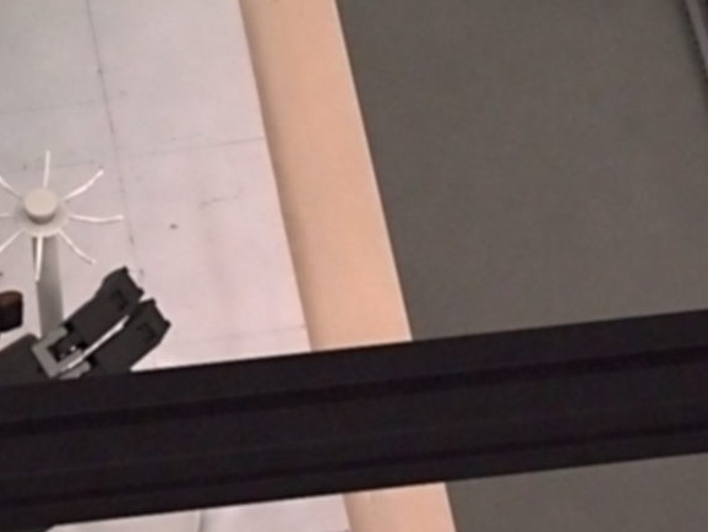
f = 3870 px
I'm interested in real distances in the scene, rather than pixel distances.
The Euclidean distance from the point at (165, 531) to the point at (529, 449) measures 167 cm.
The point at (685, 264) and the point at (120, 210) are 93 cm apart.
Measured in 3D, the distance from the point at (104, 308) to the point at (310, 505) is 41 cm.
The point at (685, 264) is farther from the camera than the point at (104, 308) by 126 cm.
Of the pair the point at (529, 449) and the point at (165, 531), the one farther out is the point at (165, 531).
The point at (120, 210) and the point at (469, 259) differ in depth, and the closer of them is the point at (120, 210).
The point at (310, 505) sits 311 cm from the camera.
